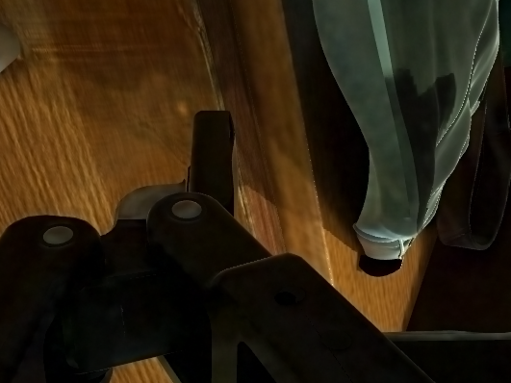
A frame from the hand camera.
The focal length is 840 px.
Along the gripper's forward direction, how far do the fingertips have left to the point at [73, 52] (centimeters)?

about 4.1 cm

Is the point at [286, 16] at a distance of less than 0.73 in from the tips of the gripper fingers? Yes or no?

no

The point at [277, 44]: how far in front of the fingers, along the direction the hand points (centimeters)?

about 3.4 cm

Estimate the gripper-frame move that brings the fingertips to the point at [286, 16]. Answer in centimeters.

left: 1.5 cm, then up: 1.7 cm, then forward: 3.3 cm

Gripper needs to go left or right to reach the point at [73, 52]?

left

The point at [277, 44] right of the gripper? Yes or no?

no

